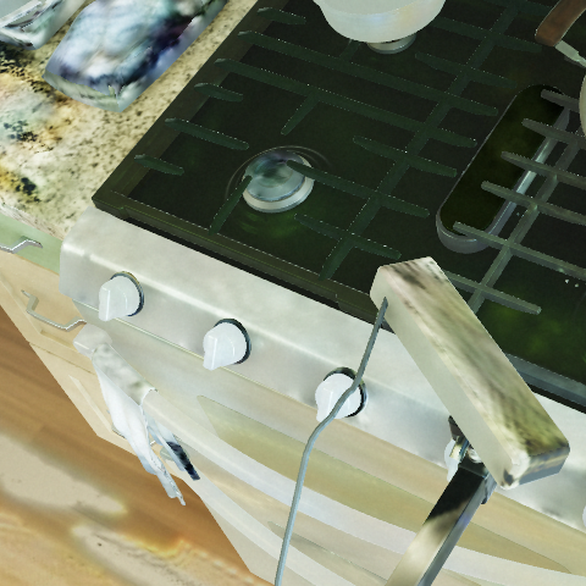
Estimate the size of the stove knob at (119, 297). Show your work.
Physical size ≈ 4.3 cm
Edge pixels: (119, 275), (119, 317)
Size in the image = 317 - 275 = 42 px
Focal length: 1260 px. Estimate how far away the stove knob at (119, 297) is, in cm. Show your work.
Distance from the camera = focal length * physical size / size in the image = 1260 * 4.3 / 42 = 129.0 cm
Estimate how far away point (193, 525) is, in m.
2.191
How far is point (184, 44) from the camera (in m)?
1.531
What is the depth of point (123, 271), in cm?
133.6
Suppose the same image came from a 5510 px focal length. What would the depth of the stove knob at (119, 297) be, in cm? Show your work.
Distance from the camera = focal length * physical size / size in the image = 5510 * 4.3 / 42 = 564.1 cm
